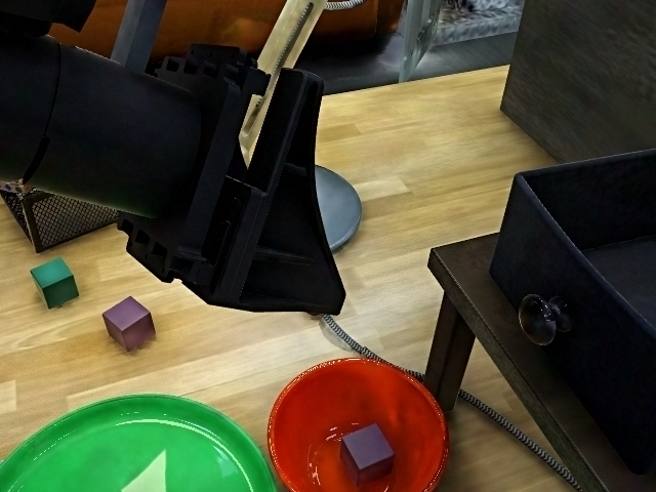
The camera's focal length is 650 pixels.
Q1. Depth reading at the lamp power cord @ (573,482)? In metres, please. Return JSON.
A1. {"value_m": 0.424}

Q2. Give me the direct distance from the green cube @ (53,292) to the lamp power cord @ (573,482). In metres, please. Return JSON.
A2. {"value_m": 0.406}

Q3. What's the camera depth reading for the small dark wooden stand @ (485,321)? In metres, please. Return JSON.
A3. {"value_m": 0.336}

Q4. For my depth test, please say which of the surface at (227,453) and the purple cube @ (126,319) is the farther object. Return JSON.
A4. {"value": "purple cube @ (126,319)"}

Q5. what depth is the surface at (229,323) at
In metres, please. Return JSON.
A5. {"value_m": 0.520}

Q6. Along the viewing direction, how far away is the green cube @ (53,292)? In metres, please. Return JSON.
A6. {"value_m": 0.517}

